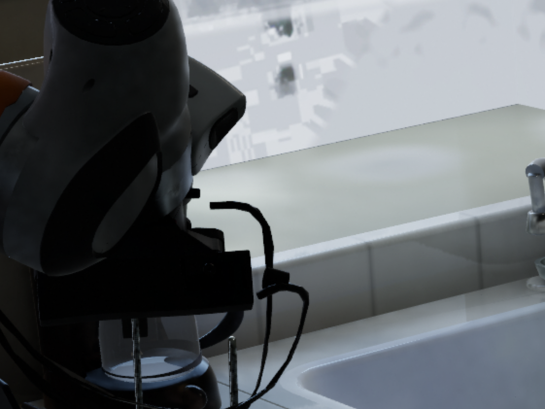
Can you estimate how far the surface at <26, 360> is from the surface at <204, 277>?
4.3 feet
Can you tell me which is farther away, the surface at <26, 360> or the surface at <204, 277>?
the surface at <26, 360>
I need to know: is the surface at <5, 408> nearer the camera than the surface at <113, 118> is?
no
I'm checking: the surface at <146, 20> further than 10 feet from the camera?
no
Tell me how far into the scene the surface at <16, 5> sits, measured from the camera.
9.9 feet
